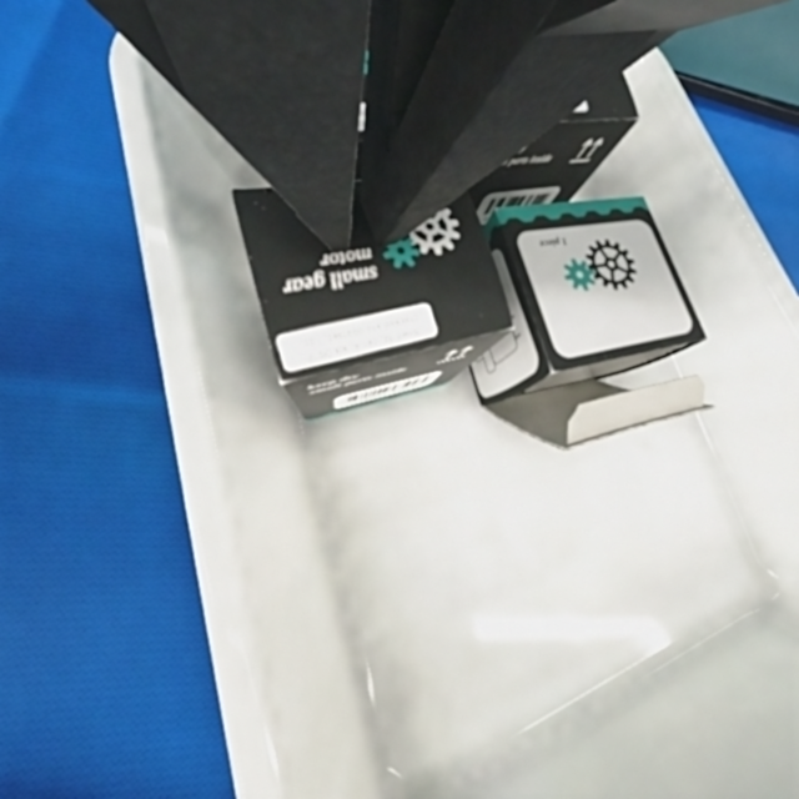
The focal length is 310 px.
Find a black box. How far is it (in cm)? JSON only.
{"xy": [601, 259], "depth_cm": 9.8}
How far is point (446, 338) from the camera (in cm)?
7.4
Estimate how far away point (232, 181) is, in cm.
13.0
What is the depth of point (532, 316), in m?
0.089
